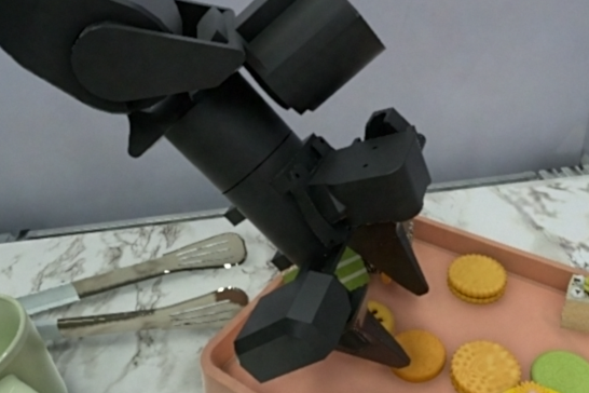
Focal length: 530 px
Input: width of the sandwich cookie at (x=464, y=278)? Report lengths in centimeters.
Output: About 4.7 cm, judging by the image.
